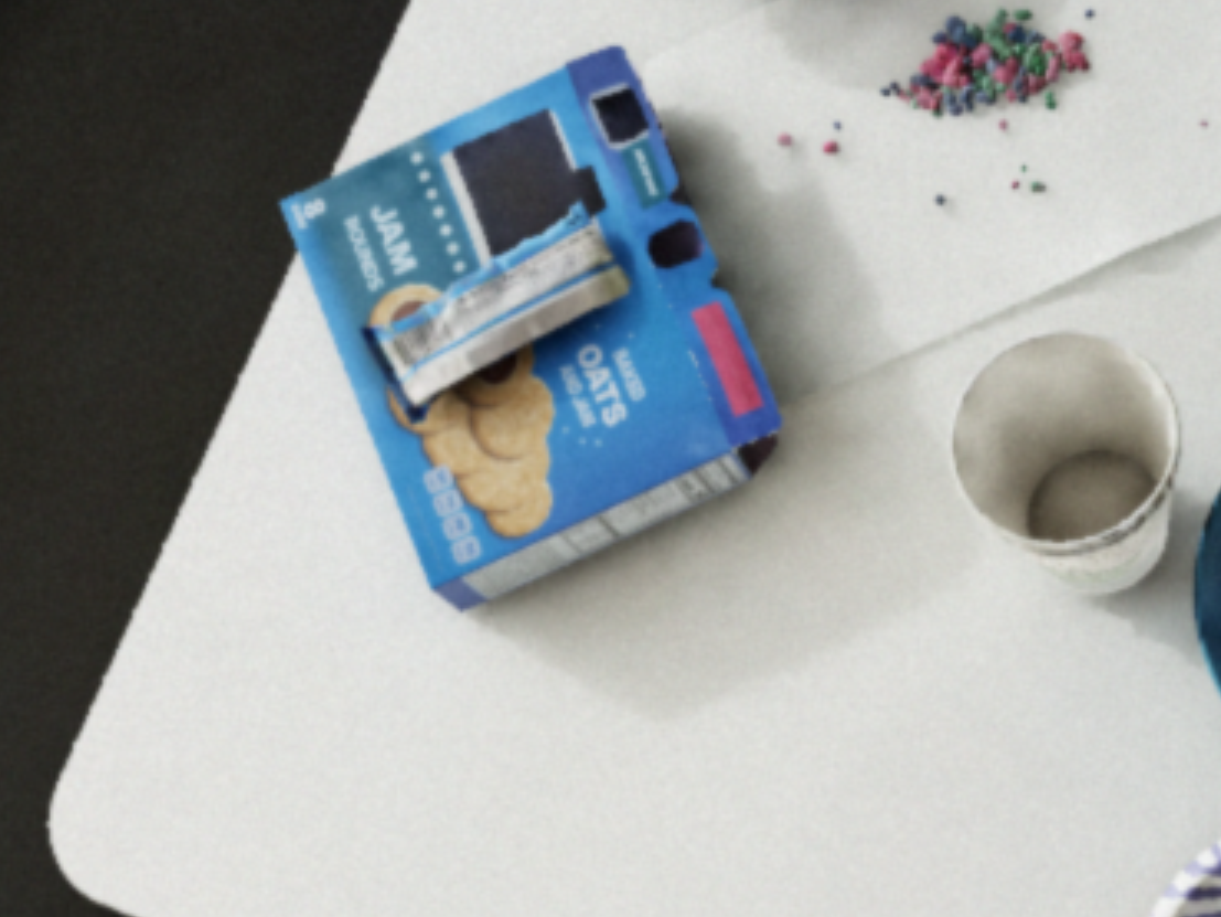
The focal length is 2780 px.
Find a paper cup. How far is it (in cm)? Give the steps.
Location: (1096, 422)
Edge pixels: (949, 438), (1180, 438)
Span in the image = 1180 − 949 = 231 px
Actual span ≈ 8.9 cm
Distance = focal length × actual span / span in the image = 2780 × 8.9 / 231 = 107.1 cm
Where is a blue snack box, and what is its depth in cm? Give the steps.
Location: (574, 475)
Edge pixels: (449, 123), (621, 539)
Span in the image = √((621 − 449)² + (539 − 123)²) = 450 px
Actual span ≈ 20.2 cm
Distance = focal length × actual span / span in the image = 2780 × 20.2 / 450 = 124.8 cm
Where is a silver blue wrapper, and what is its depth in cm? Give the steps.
Location: (534, 289)
Edge pixels: (384, 379), (608, 250)
Span in the image = √((608 − 384)² + (379 − 250)²) = 258 px
Actual span ≈ 11.2 cm
Distance = focal length × actual span / span in the image = 2780 × 11.2 / 258 = 120.7 cm
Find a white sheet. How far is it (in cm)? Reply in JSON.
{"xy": [1136, 177], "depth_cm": 121.0}
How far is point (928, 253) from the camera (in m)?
1.22
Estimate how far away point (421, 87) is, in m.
1.28
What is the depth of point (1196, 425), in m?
1.19
